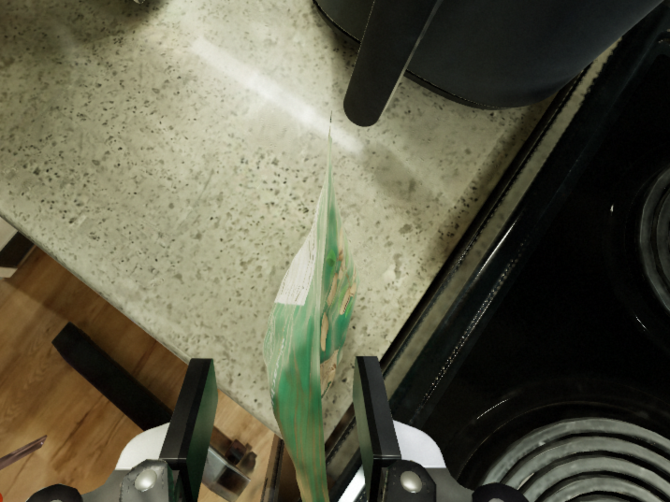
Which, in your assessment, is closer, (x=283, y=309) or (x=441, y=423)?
(x=283, y=309)

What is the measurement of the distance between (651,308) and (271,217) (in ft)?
1.00

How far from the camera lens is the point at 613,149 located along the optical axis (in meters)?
0.31

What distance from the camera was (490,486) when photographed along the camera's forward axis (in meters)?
0.10

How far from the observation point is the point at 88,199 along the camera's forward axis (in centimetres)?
31.8

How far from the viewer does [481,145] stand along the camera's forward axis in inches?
13.90

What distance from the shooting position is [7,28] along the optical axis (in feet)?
1.07

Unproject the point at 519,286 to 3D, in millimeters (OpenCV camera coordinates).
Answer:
(130, 24, 290)

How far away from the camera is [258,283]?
324 mm

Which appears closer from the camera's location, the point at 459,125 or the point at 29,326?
the point at 459,125

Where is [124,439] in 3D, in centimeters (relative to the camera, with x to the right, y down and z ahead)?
(-62.6, 55.4, 109.7)

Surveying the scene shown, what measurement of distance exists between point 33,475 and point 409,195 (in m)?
1.39

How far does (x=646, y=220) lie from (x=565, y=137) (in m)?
0.08

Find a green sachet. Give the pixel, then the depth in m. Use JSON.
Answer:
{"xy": [316, 314], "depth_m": 0.145}

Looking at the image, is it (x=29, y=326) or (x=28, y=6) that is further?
(x=29, y=326)

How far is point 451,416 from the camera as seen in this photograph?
27.6 centimetres

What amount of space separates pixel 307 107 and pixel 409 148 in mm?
101

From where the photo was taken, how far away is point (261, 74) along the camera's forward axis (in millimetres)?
343
